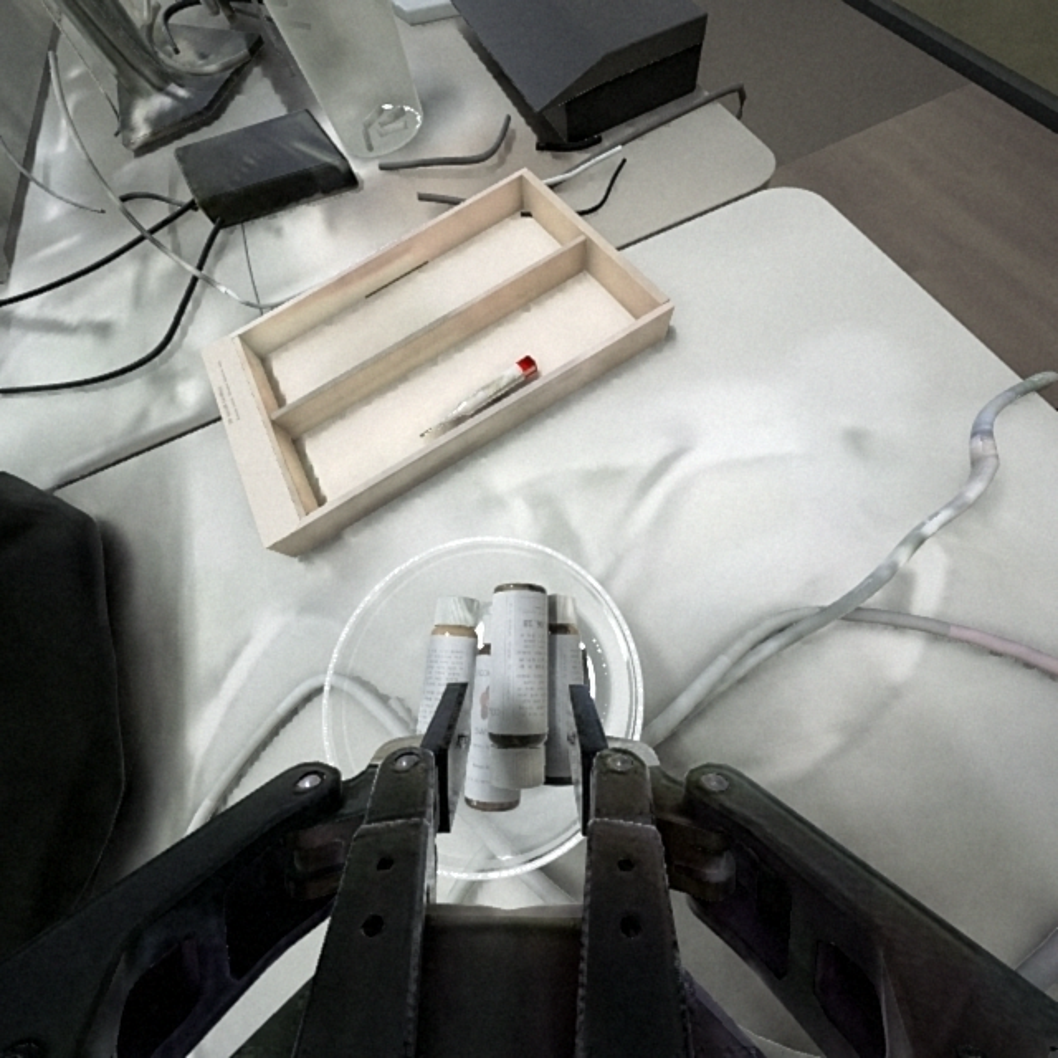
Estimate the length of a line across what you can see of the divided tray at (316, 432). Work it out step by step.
Actual span ≈ 29.4 cm
Opposite edges: (235, 461), (611, 246)
Span in pixels = √((611 - 235)² + (461 - 246)²) = 433 px
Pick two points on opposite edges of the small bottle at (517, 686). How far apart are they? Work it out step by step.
Actual span ≈ 2.3 cm
Opposite edges: (489, 686), (547, 686)
Span in pixels = 547 - 489 = 58 px
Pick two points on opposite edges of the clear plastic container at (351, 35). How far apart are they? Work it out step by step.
Actual span ≈ 9.0 cm
Opposite edges: (310, 85), (399, 37)
Span in pixels = √((399 - 310)² + (85 - 37)²) = 101 px
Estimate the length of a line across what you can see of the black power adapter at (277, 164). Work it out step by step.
Actual span ≈ 15.1 cm
Opposite edges: (190, 191), (337, 146)
Span in pixels = √((337 - 190)² + (191 - 146)²) = 154 px
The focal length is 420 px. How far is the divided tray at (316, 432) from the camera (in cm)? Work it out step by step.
Distance = focal length × actual span / span in pixels = 420 × 29.4 / 433 = 28.5 cm
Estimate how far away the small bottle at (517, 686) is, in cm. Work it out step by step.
Distance = focal length × actual span / span in pixels = 420 × 2.3 / 58 = 16.7 cm
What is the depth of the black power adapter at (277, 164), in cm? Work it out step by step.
Distance = focal length × actual span / span in pixels = 420 × 15.1 / 154 = 41.2 cm
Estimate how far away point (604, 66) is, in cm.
32.7
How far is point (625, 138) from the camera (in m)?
0.358
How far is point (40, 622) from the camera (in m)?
0.232
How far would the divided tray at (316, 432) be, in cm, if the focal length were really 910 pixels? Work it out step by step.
Distance = focal length × actual span / span in pixels = 910 × 29.4 / 433 = 61.8 cm
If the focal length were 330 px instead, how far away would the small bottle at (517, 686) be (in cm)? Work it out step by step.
Distance = focal length × actual span / span in pixels = 330 × 2.3 / 58 = 13.1 cm
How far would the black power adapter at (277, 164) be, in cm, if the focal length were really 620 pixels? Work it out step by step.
Distance = focal length × actual span / span in pixels = 620 × 15.1 / 154 = 60.8 cm
